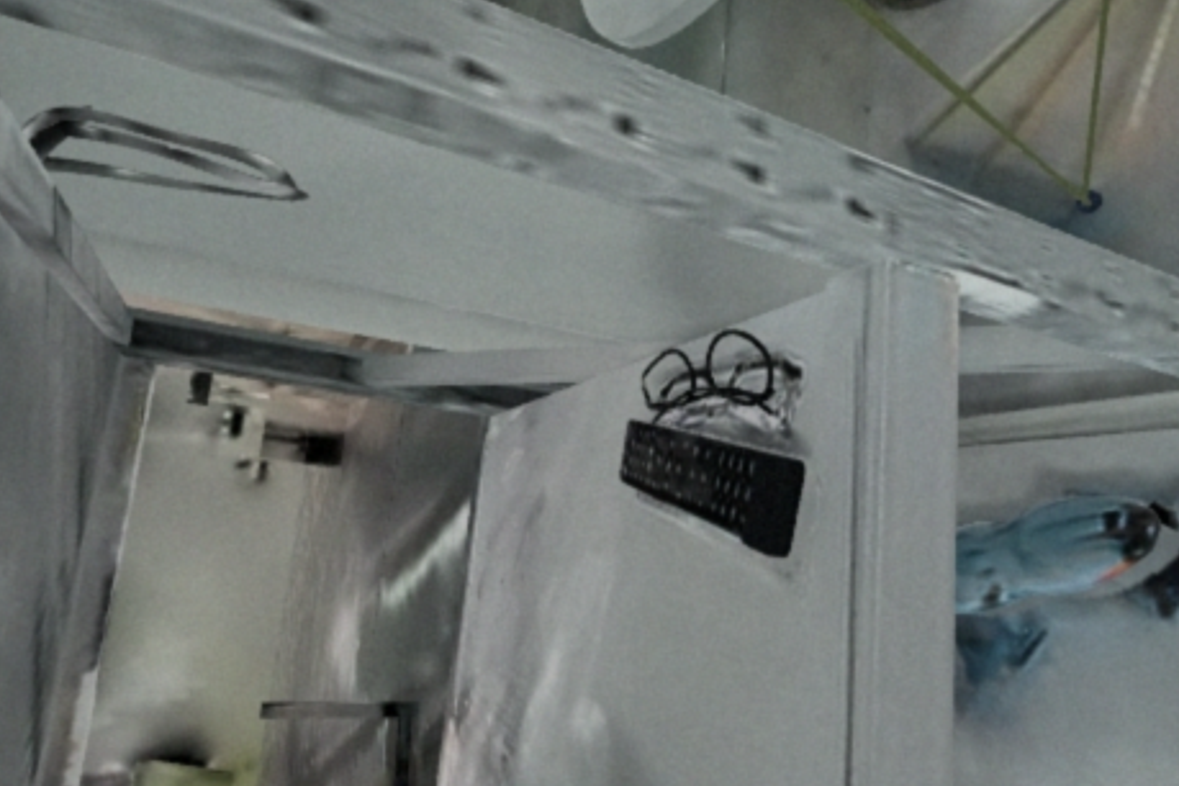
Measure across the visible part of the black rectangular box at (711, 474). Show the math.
True span ≈ 4.7 cm
Edges: (700, 521), (720, 439)
Span in pixels = sqrt((720 - 700)^2 + (521 - 439)^2) = 84 px
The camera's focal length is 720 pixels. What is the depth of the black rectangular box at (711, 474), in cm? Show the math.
Depth = focal length * true span / span in pixels = 720 * 4.7 / 84 = 40.3 cm
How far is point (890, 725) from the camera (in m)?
0.30
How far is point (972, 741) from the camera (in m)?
0.70
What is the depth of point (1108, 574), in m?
0.57
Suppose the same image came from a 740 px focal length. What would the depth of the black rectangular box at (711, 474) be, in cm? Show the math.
Depth = focal length * true span / span in pixels = 740 * 4.7 / 84 = 41.4 cm
